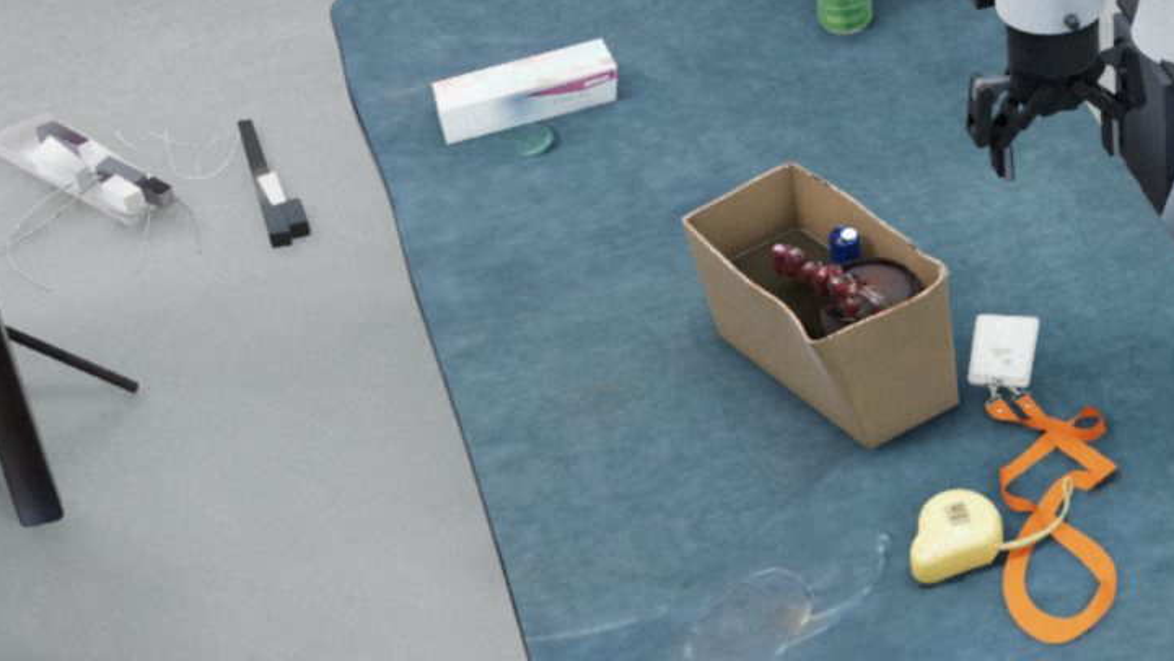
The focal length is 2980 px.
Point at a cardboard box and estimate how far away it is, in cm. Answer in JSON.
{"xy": [878, 401], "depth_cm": 266.6}
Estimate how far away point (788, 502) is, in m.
2.660
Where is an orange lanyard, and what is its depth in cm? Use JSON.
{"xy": [1086, 455], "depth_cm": 263.9}
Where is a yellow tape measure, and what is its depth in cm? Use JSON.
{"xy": [945, 533], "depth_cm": 255.0}
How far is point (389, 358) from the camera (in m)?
4.076
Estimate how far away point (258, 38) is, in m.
4.762
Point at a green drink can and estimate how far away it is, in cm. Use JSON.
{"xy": [842, 8], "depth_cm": 318.9}
